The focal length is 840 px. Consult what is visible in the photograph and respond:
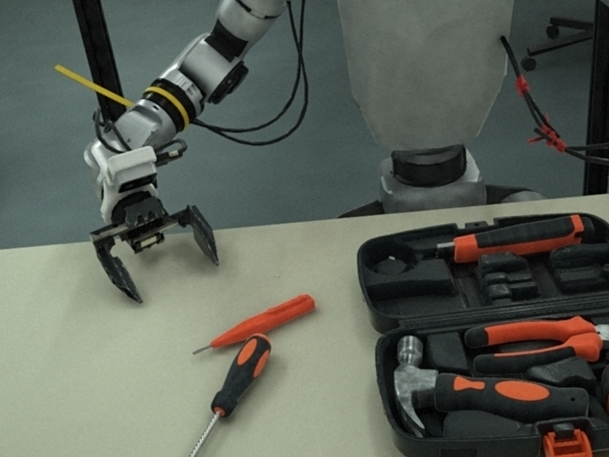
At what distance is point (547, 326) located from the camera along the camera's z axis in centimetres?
70.0

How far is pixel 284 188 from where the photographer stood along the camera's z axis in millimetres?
2647

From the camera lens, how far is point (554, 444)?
1.980 feet

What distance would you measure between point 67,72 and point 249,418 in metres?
0.563

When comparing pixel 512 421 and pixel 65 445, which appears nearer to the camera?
pixel 512 421

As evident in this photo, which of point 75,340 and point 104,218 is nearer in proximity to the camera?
point 75,340

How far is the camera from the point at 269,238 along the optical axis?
925 millimetres

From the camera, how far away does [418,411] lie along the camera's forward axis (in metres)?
0.669

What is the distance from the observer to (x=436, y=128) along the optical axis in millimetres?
989

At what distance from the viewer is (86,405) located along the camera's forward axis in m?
0.727

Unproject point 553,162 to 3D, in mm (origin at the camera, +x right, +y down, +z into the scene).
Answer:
(765, -203, 2594)

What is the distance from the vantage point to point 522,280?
773mm

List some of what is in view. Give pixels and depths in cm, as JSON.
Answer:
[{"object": "orange voltage tester screwdriver", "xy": [277, 319], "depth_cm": 78.5}]

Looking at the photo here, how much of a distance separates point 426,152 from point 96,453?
0.558 m

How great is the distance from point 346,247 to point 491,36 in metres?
0.278

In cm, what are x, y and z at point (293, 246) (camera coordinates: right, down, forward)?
(-1.2, 1.9, 90.6)

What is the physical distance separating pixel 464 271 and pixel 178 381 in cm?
29.2

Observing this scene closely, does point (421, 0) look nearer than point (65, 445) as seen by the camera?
No
